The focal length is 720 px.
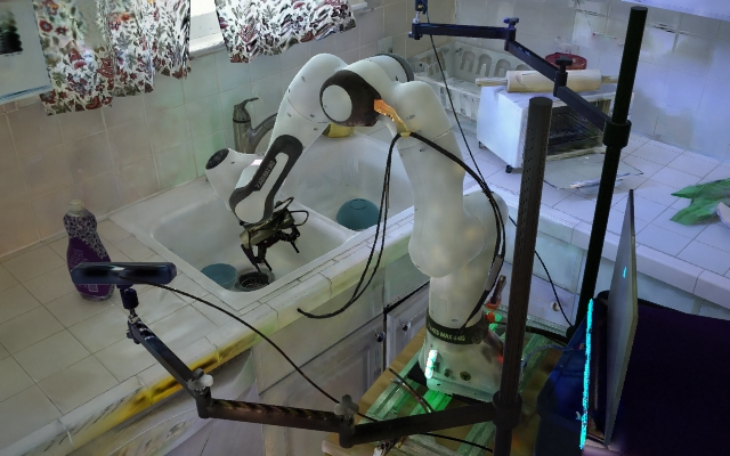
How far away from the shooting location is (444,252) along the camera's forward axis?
1283mm

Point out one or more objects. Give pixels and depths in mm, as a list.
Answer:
- rolling pin (535, 84): 2021 mm
- green cloth (702, 194): 1917 mm
- purple bottle (88, 237): 1483 mm

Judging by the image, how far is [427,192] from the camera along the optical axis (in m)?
1.32

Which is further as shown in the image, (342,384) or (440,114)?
(342,384)

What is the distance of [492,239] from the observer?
1385mm

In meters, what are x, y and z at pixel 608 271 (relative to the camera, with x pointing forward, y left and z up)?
(1.824, -0.617, -0.111)

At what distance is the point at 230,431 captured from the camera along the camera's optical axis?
1569 mm

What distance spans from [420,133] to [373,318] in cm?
69.7

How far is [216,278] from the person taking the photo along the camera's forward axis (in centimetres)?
195.9

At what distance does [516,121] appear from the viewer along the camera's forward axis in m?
1.99

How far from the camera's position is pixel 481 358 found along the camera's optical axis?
1452 mm

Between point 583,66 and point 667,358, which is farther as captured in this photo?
point 583,66

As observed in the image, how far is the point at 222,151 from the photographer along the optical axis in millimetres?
1643

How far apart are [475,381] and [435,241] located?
358mm

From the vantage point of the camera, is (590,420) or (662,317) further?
(662,317)

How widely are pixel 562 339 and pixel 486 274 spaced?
0.32 metres

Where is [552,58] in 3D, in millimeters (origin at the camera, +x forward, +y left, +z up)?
(2125, -554, 500)

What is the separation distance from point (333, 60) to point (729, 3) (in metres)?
0.97
